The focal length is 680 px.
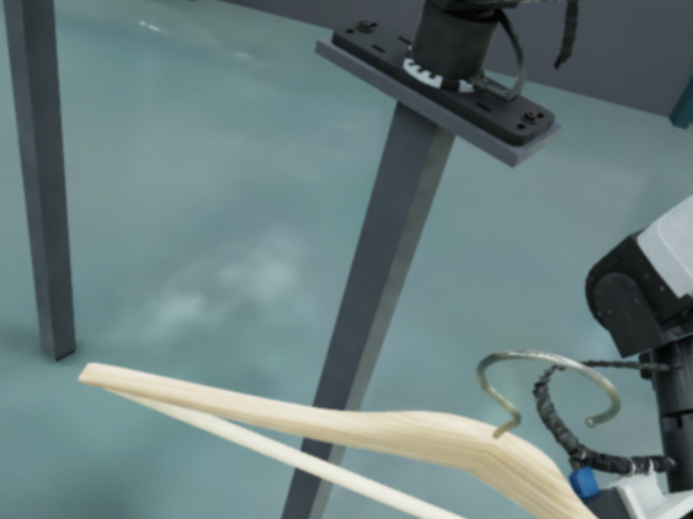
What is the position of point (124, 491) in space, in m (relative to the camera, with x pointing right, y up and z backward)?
(-0.378, -0.398, -1.199)

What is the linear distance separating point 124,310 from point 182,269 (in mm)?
180

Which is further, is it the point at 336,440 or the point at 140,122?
the point at 140,122

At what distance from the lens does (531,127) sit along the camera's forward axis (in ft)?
1.763

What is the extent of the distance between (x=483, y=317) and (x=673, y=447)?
4.272 feet

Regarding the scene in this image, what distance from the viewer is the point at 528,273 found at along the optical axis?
190.2cm

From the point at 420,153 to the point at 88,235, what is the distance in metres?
1.254

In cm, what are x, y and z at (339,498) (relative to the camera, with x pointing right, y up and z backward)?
(-1.3, -44.1, -126.3)

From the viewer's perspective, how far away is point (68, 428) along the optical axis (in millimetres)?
1268

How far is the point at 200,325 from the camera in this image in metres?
1.516

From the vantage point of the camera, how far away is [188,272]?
163.3 centimetres

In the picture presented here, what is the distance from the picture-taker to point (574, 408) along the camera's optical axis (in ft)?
5.075

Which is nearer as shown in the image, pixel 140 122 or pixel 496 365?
pixel 496 365

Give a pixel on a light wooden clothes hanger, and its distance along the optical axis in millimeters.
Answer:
(399, 431), 300 millimeters

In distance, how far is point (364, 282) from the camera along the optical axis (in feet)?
2.351

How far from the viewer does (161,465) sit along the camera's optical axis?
4.094 ft

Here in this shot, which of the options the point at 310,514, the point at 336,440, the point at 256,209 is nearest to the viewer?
the point at 336,440

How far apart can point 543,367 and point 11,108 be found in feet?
5.282
